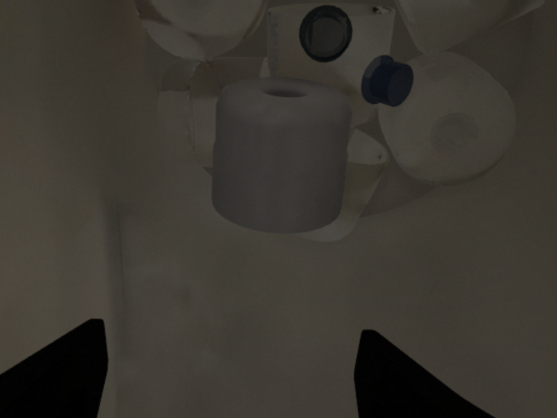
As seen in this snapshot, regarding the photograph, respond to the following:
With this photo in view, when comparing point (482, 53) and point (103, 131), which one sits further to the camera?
point (482, 53)

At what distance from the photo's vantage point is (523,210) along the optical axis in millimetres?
228

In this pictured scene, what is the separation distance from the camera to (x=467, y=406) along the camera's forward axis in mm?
75

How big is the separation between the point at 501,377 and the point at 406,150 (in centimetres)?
11.1

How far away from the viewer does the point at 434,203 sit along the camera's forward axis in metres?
0.293

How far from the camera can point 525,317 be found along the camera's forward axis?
7.43 inches

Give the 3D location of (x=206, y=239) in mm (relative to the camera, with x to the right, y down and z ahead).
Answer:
(-39, 16, 260)

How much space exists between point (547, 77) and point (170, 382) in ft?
0.728

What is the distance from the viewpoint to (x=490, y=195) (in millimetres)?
257

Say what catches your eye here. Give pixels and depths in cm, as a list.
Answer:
- small blue cap (396, 86): 23.7 cm
- small black cap (316, 33): 21.5 cm

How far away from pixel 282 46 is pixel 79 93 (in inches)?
3.69

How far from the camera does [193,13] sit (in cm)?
22.7

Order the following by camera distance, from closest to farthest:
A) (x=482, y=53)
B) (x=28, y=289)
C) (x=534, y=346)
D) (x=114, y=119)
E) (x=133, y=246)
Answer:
(x=28, y=289), (x=534, y=346), (x=133, y=246), (x=114, y=119), (x=482, y=53)

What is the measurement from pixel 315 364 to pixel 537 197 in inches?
4.82

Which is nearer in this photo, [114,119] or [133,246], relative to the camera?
[133,246]

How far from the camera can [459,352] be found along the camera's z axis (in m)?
0.195

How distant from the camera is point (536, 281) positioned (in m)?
0.196

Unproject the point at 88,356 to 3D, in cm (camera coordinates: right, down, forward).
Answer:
(-3.8, 3.0, 9.6)
